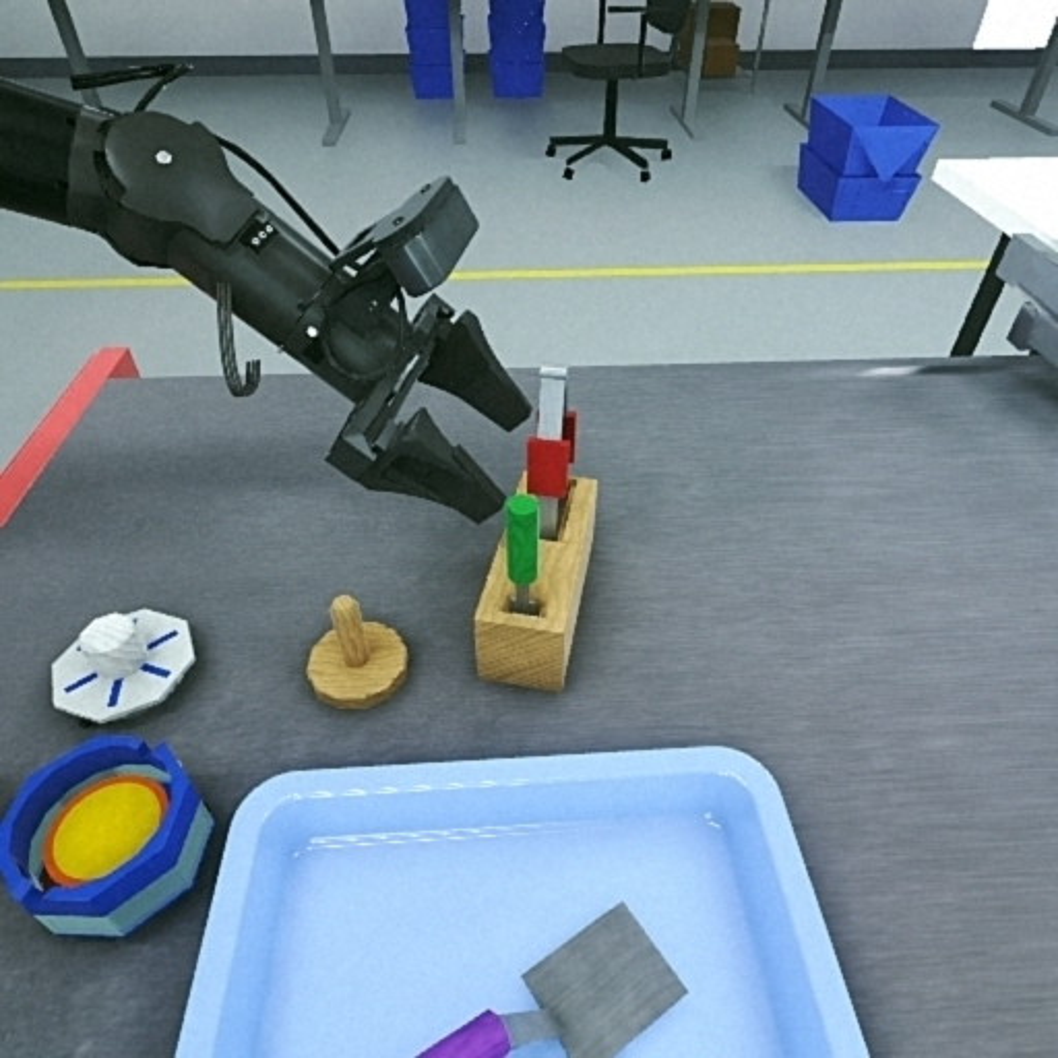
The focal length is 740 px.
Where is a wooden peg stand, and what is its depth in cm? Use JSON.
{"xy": [356, 664], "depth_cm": 43.7}
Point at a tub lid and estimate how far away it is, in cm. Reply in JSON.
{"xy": [122, 664], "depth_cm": 42.3}
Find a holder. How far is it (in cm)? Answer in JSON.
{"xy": [558, 600], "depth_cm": 42.1}
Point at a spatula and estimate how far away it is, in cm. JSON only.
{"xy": [608, 999], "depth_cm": 31.9}
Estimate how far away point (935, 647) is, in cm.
46.6
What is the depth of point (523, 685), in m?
0.443
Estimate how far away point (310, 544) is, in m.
0.536
